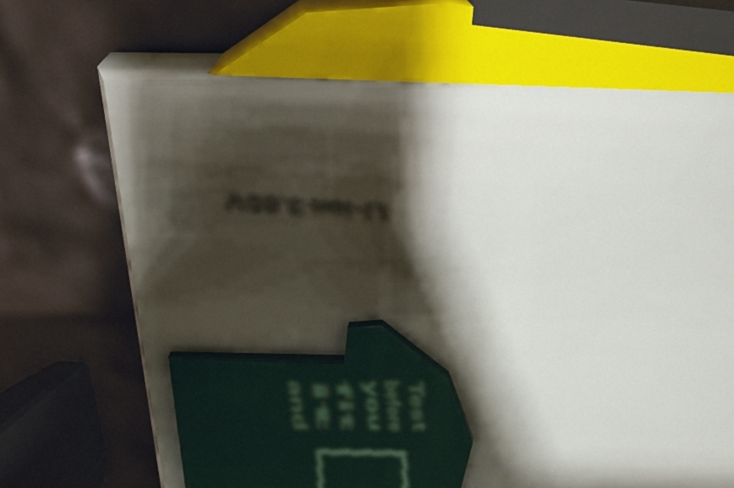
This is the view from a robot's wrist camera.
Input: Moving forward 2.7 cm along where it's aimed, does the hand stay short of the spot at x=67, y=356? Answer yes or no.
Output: no
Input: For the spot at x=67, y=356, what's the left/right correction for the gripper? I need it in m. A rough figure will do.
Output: 0.05 m left
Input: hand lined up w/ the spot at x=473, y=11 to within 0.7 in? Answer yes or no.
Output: no
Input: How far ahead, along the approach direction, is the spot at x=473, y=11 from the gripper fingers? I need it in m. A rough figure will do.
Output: 0.01 m
